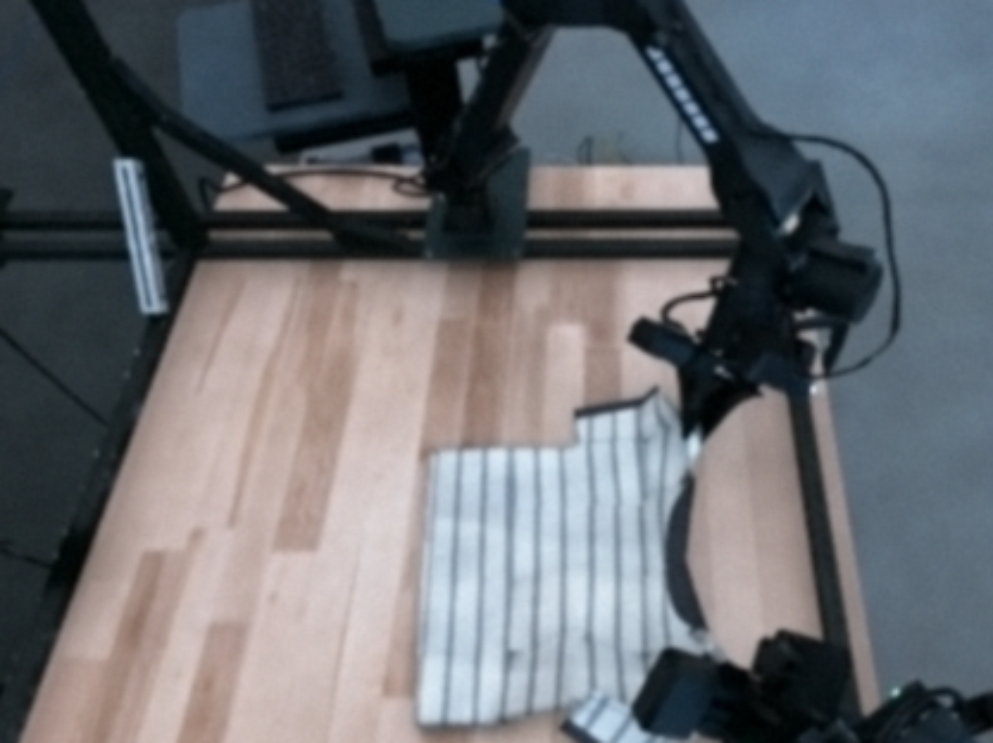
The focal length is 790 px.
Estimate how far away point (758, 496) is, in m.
0.816
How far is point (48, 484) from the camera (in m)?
1.723
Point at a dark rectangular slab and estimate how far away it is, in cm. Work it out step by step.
Pixel: (301, 32)
Edges: (257, 53), (330, 38)
Apparent size = sqrt((330 - 257)^2 + (53 - 38)^2) = 75 px
Physical size ≈ 14.1 cm
Distance = focal length * physical size / apparent size = 790 * 14.1 / 75 = 148.5 cm
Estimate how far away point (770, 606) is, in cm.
75.4
